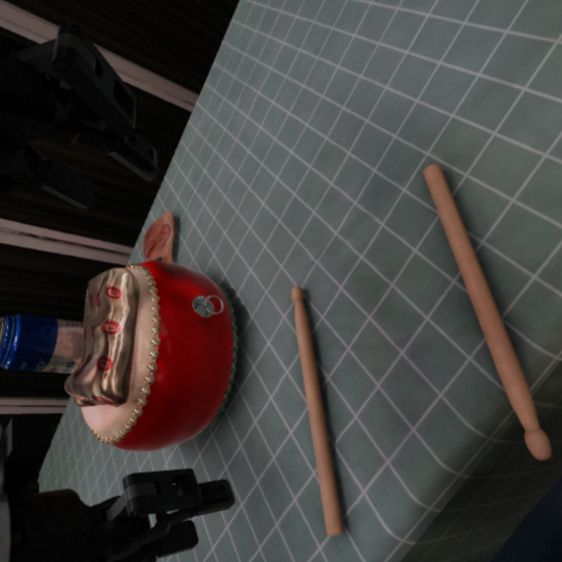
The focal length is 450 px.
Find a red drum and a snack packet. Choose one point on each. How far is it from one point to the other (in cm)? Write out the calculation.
Red drum: pixel (180, 330), depth ~ 50.5 cm
Snack packet: pixel (109, 361), depth ~ 48.2 cm
Offset in the image plane ~ 7.6 cm
Depth offset = 50.5 - 48.2 = 2.3 cm
Straight-line distance = sqrt(offset in the image plane**2 + depth offset**2) = sqrt(7.6**2 + 2.3**2) = 7.9 cm
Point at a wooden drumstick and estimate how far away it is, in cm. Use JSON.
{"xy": [329, 515], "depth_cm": 39.5}
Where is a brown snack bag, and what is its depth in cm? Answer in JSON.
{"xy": [163, 242], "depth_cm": 77.4}
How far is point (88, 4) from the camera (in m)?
0.92
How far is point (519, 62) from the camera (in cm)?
36.6
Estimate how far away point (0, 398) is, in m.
1.26
